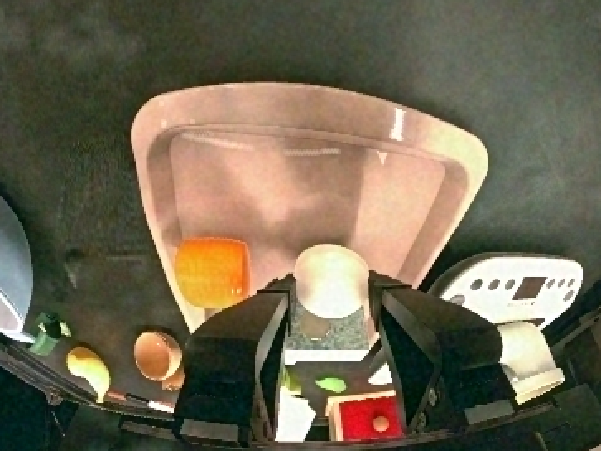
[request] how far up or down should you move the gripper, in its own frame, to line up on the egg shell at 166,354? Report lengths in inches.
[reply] 4.8 inches down.
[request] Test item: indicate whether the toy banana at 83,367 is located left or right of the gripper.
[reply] Left.
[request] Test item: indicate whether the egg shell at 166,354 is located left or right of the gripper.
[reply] Left.
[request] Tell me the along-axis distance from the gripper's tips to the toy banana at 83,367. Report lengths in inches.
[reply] Roughly 1.1 inches.
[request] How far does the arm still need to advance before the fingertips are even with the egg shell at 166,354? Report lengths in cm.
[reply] Roughly 4.7 centimetres.
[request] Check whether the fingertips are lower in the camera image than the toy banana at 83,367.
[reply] No.
